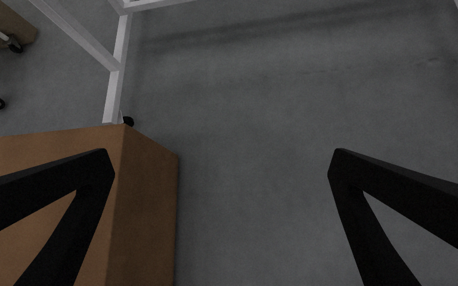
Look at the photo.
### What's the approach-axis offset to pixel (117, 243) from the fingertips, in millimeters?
approximately 136 millimeters

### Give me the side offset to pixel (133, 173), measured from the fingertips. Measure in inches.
left by 7.0 inches

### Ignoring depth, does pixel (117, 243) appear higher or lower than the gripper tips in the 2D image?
lower

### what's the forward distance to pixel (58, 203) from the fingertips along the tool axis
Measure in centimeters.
approximately 18.6 centimeters

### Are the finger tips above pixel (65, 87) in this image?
no

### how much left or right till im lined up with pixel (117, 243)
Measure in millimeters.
left by 178 millimeters

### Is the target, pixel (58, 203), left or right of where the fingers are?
left

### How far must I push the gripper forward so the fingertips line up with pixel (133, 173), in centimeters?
approximately 24.3 centimeters

